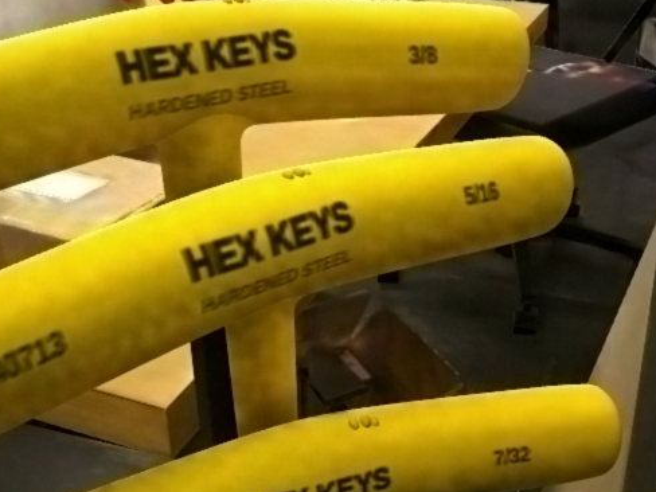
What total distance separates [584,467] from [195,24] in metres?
0.094

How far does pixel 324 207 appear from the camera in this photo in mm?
131

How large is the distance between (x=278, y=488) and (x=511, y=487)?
1.56 inches

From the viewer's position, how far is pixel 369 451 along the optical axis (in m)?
0.128

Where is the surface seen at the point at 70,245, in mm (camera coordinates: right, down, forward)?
(-35, 0, 120)

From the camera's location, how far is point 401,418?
0.434 feet

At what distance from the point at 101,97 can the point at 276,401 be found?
5.5cm

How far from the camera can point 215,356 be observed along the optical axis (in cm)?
16.3

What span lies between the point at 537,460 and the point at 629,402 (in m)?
0.410

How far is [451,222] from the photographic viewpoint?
0.145 m

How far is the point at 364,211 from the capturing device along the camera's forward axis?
0.441ft

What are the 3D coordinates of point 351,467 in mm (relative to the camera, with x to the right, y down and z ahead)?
(4, 33, 127)

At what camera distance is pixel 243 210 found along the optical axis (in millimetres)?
126

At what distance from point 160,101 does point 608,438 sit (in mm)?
89

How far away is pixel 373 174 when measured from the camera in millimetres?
138

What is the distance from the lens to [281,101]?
144 mm

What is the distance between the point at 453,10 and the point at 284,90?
0.126 feet

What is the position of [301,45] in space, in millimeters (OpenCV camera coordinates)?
(-4, -32, 141)
